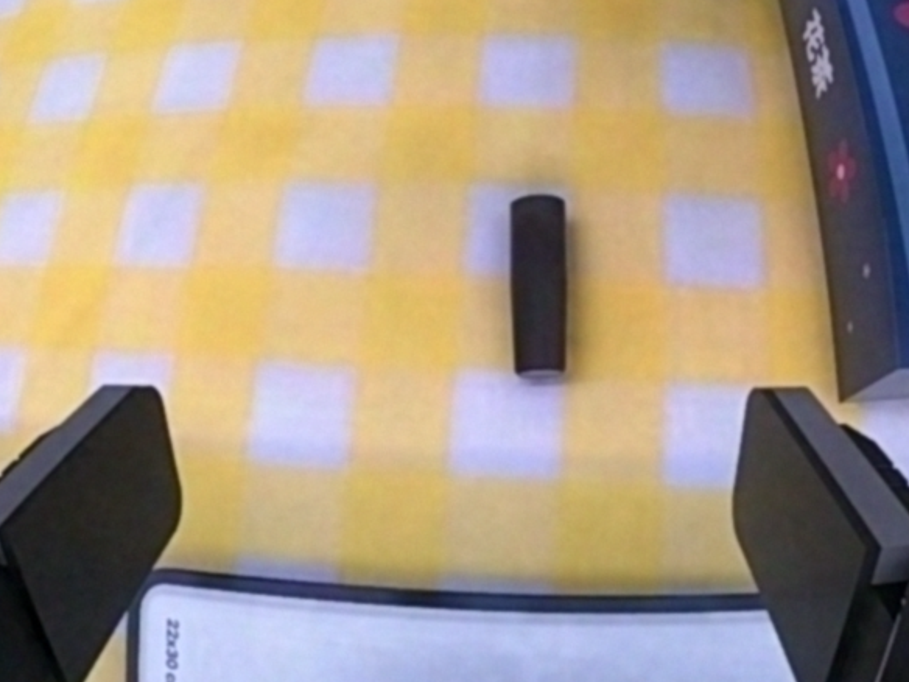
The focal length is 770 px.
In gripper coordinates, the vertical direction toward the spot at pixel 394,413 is down.
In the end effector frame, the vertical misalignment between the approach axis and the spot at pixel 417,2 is 2.7 in up.
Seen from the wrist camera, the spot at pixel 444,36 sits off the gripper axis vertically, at 2.2 in up.
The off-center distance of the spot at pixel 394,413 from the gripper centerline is 0.9 in to the left.
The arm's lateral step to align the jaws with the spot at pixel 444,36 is 0.5 in to the left.
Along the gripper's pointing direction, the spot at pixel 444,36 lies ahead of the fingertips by 6.4 in.
